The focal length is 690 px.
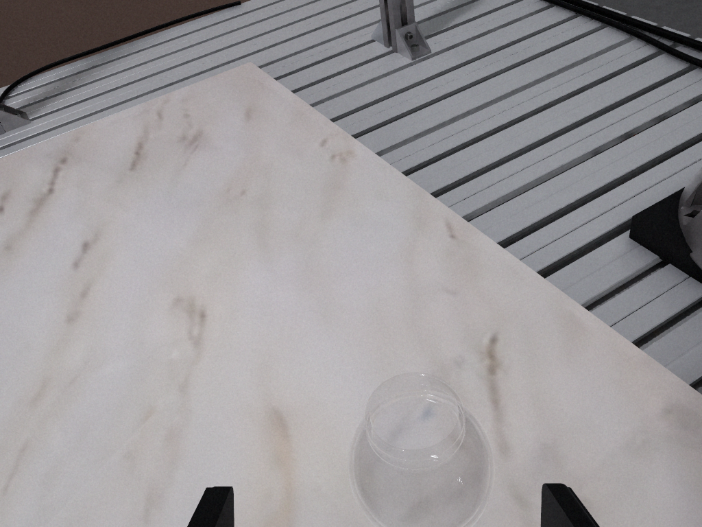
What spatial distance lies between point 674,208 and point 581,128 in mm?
162

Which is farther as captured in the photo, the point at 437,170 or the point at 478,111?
the point at 478,111

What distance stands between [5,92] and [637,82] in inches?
29.93

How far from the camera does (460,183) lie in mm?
628

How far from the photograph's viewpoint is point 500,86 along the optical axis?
73.0 cm

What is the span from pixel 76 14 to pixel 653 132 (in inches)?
63.70

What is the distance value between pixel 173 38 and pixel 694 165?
0.698m

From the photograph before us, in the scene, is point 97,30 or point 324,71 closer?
point 324,71

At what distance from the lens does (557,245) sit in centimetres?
53.5

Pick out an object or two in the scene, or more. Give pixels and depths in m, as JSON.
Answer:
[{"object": "clear glass jar", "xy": [420, 476], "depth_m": 0.325}]

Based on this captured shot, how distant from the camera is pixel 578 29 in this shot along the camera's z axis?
80.5 cm

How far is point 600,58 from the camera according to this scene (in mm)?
746

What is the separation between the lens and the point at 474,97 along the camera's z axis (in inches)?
28.43

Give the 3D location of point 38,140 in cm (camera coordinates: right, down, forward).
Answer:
(-35.7, -14.1, 78.6)

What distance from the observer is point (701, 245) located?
472 millimetres

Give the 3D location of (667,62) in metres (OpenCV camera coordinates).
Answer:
(0.331, -0.211, 0.721)

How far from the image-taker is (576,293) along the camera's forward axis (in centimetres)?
49.4

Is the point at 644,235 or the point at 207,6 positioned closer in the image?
the point at 644,235
